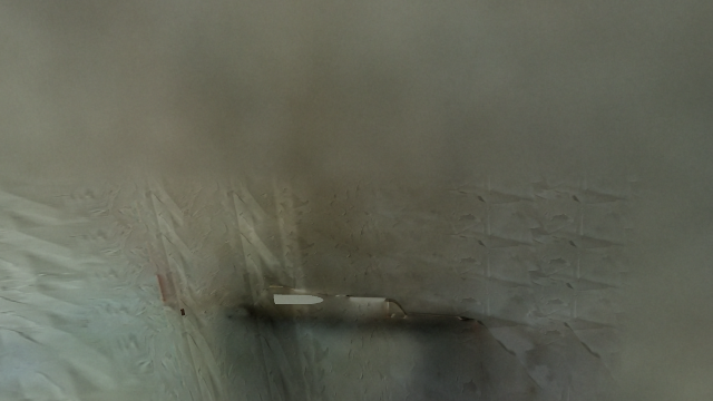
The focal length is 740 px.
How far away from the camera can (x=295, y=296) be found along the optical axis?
2.236 metres

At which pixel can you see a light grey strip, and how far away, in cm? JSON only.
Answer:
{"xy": [291, 297], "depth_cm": 223.9}

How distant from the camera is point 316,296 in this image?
2.226 m

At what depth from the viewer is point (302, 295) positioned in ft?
7.321
